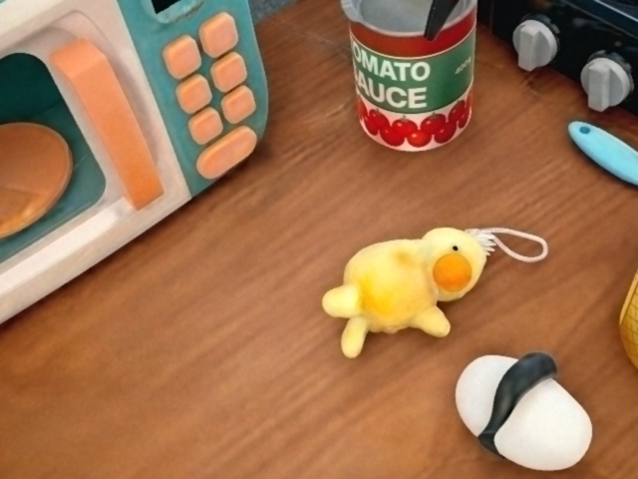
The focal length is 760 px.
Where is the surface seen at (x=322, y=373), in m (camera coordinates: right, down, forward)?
(0.002, 0.062, 0.349)

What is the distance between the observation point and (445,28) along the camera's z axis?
35.6cm

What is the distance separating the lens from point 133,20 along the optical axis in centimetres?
32.1

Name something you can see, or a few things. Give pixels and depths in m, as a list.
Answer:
- yellow duck doll [439,263]: 0.336 m
- white egg [500,392]: 0.284 m
- spatula [610,148]: 0.393 m

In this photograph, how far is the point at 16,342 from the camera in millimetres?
380

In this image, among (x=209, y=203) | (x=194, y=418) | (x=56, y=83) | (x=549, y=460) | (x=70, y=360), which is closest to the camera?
(x=549, y=460)

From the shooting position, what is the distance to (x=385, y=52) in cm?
36.9

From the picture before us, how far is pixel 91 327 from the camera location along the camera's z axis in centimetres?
38.0

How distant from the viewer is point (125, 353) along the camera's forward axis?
0.369 m

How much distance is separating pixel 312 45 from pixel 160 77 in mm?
161

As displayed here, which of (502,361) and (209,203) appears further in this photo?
(209,203)

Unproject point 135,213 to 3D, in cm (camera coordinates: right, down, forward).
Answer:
(-9.5, -1.4, 38.9)

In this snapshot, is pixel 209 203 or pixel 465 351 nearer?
pixel 465 351

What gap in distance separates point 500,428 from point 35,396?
217 mm

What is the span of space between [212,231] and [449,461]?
6.80 inches

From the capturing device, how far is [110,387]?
359mm

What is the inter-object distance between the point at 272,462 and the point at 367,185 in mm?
159

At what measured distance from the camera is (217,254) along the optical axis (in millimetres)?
397
